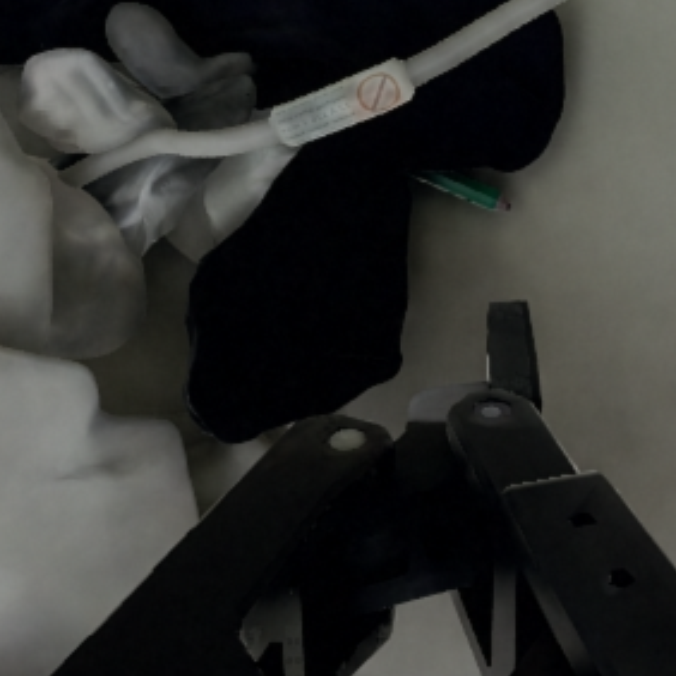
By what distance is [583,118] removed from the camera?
312 mm

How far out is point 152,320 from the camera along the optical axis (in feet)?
1.113

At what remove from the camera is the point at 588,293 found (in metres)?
0.310

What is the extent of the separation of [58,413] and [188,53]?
116mm

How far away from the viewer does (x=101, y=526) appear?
0.257 metres

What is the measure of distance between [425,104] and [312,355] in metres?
0.090

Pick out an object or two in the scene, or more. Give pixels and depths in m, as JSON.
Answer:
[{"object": "pale lumpy cloth", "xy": [75, 106], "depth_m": 0.277}, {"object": "black sock", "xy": [260, 370], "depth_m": 0.265}]

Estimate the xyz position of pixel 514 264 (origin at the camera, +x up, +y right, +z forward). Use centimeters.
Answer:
(2.5, 5.9, 31.5)

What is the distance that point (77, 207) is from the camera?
287 millimetres

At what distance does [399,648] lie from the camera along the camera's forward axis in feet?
1.046

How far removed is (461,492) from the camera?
121 mm

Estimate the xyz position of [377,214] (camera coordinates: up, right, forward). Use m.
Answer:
(0.039, 0.013, 0.300)

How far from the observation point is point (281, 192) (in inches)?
11.94

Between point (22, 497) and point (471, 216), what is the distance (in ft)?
0.515
